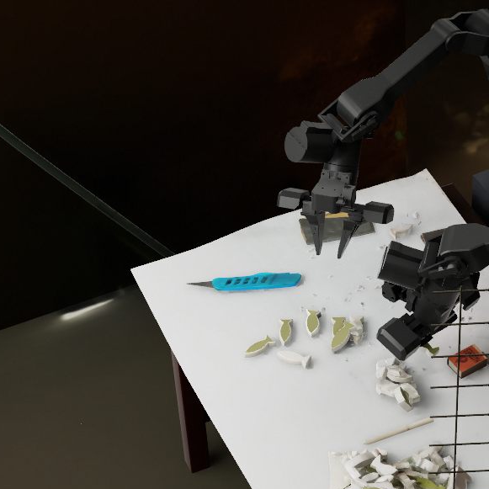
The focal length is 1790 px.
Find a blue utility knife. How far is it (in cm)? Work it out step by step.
Pixel: (220, 284)
Endpoints: (191, 284), (301, 279)
Apparent size = √((301 − 191)² + (284 − 279)²) = 110 px
Actual size ≈ 19.0 cm
Depth = focal length × actual size ÷ apparent size = 1790 × 19.0 ÷ 110 = 309.2 cm
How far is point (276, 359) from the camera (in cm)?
296.9
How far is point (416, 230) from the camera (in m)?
3.159
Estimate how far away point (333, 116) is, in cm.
290.5
